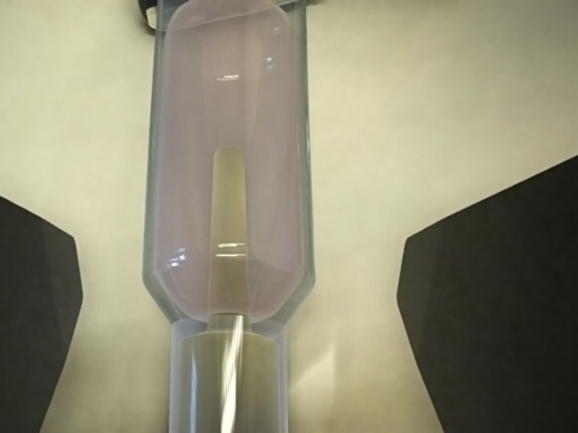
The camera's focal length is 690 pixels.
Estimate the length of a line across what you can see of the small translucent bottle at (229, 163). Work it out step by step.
Actual span ≈ 3.1 cm
Endpoints: (147, 163), (310, 163)
Span in pixels = 310 − 147 = 163 px
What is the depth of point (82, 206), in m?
0.15
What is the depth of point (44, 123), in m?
0.16
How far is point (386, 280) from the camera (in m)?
0.15
